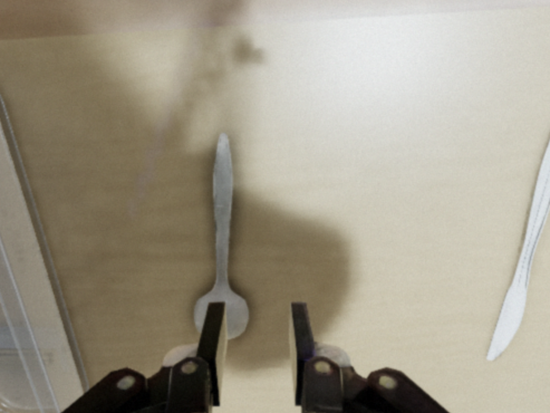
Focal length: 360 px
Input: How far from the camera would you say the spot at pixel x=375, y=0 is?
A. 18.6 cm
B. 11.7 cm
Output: A.
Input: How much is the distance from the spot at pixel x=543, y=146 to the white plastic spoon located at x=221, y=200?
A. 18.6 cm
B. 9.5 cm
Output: A.
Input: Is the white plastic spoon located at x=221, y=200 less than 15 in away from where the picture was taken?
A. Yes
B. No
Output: A.
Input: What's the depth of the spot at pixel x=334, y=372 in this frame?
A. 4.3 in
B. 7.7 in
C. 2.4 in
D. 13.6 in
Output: A.
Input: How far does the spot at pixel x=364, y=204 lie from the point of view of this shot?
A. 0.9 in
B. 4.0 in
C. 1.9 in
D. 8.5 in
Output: D.
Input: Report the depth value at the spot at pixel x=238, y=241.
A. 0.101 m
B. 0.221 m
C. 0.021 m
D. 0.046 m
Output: B.
